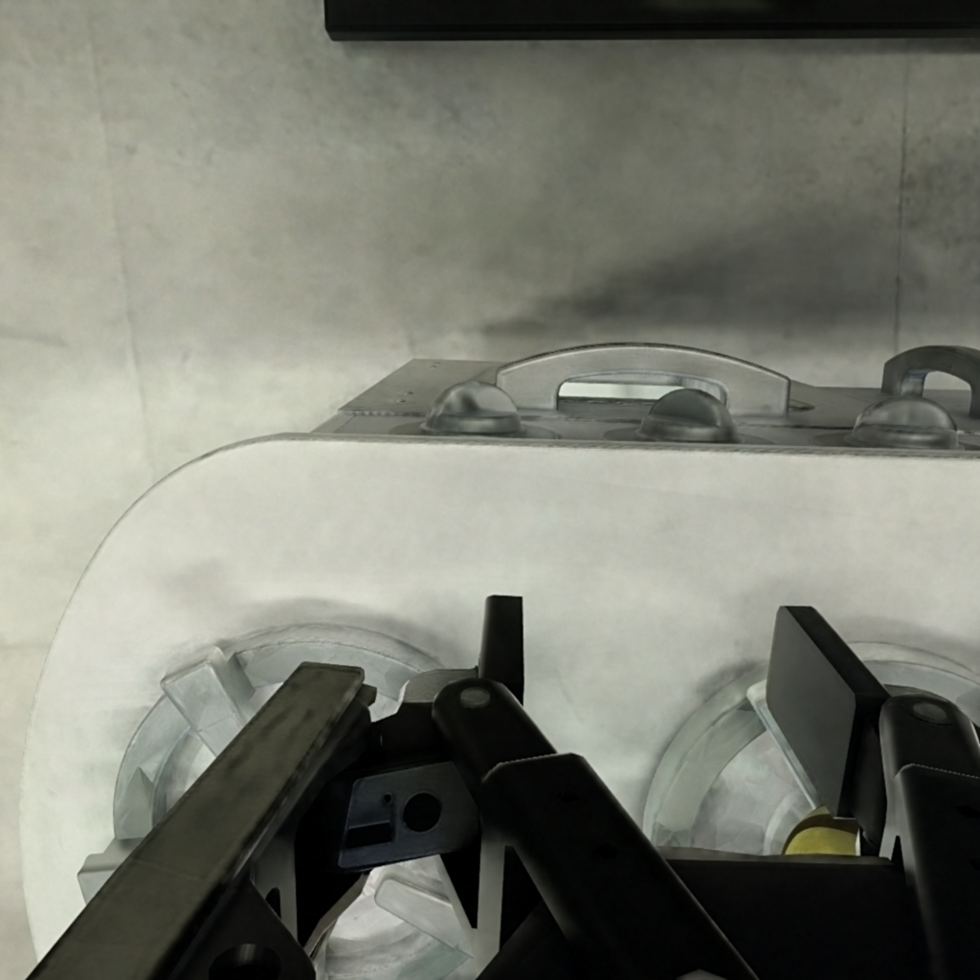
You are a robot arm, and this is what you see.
Q1. Seen from my wrist camera, is point (850,487) above or below my line, and how far, in millimetres?
A1. up 4

Q2. What left-right shift would put the TCP in line with point (977,641), in millimetres?
A2. right 120

Q3. The gripper needs to line up with point (850,487); what side-to-side move does that take, in millimetres?
A3. right 76

Q4. Shift needed to aim at point (931,438), excluding any forward motion, in millimetres?
A4. right 115, up 11

Q5. Range to point (931,438), in millimetres? Leave out the unit.
A5. 287

Q6. What's the approach distance from the fingertips to point (850,487), in millimetres? Leave out the unit.
A6. 92

